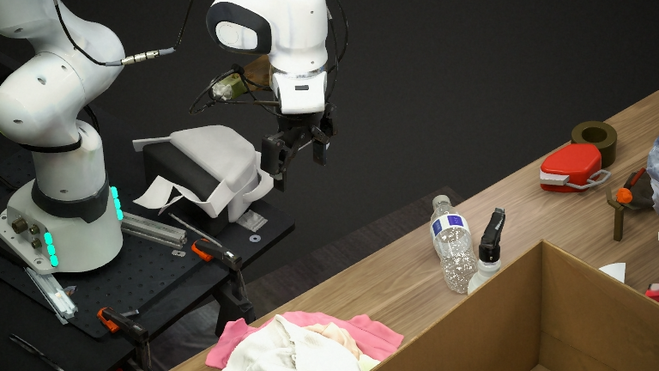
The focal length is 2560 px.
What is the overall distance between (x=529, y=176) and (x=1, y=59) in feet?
3.28

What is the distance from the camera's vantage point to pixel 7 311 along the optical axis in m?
4.15

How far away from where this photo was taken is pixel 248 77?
3841mm

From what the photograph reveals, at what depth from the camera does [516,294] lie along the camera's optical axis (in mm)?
3919

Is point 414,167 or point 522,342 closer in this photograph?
point 522,342

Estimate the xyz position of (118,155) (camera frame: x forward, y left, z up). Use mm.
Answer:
(4457, 366, 53)

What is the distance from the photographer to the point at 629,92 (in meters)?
5.76

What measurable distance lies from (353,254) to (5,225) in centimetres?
126.4

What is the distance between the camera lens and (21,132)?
154.00 inches

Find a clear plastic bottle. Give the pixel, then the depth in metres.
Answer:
[457, 236], 4.235 metres

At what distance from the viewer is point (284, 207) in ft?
18.00

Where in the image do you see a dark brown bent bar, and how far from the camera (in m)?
[619, 221], 4.280 m

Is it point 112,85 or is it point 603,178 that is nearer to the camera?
point 603,178

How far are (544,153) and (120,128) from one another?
1.37 m

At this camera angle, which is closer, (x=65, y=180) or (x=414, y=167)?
(x=65, y=180)

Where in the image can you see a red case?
(587, 139)

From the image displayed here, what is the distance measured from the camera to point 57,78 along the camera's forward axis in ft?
12.90

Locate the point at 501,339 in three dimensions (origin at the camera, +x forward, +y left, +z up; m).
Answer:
(3.938, -0.264, -0.237)

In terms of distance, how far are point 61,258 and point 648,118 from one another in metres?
1.11

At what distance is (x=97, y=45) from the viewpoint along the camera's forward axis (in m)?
3.98
